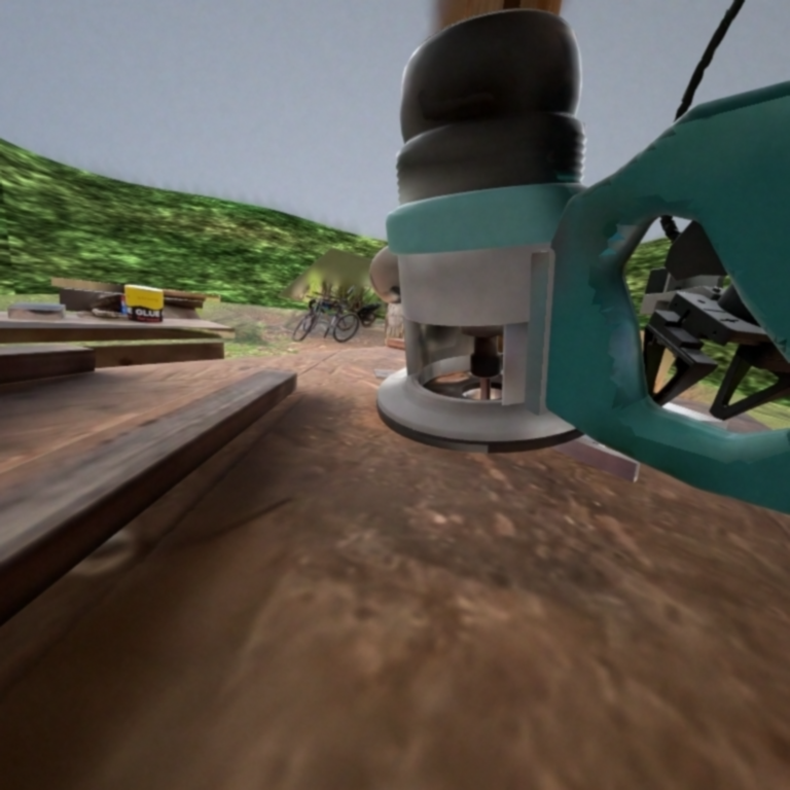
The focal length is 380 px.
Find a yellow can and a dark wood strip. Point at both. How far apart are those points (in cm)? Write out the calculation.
Yellow can: at (152, 298), depth ≈ 101.1 cm
Dark wood strip: at (102, 474), depth ≈ 11.5 cm
Difference in the image plane ≈ 62.9 cm
Depth difference = 101.1 - 11.5 = 89.6 cm
Distance = √(difference in the image plane² + depth difference²) = √(62.9² + 89.6²) = 109.5 cm
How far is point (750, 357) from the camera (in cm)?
27.9
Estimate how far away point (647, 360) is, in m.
0.326
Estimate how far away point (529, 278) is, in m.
0.188
